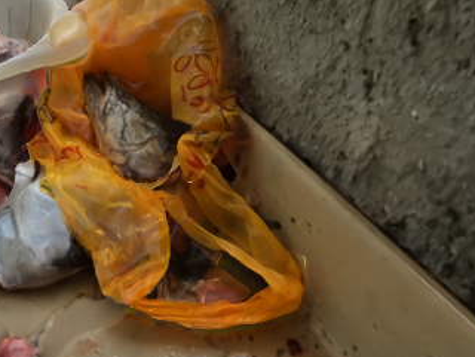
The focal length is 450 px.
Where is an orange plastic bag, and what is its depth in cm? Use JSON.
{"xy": [172, 82], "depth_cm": 34.0}
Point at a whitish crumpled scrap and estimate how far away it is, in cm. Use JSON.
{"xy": [34, 246], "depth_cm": 27.9}
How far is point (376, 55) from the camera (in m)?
0.25
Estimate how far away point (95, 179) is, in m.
0.31
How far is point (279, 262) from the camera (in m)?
0.29
